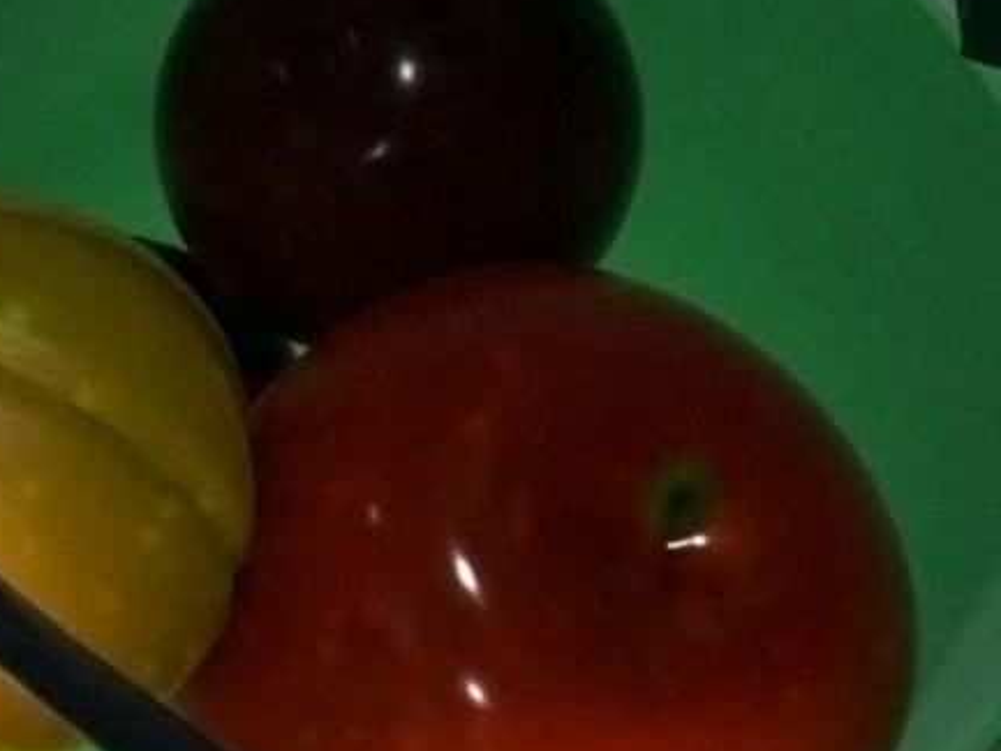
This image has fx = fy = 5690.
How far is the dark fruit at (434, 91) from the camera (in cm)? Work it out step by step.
Real span ≈ 5.3 cm
Opposite edges: (157, 170), (625, 38)
Span in pixels = sqrt((625 - 157)^2 + (170 - 38)^2) = 486 px
Depth = focal length * real span / span in pixels = 5690 * 5.3 / 486 = 62.1 cm
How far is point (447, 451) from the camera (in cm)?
57.0
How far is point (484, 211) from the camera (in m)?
0.605
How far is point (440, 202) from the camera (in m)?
0.603
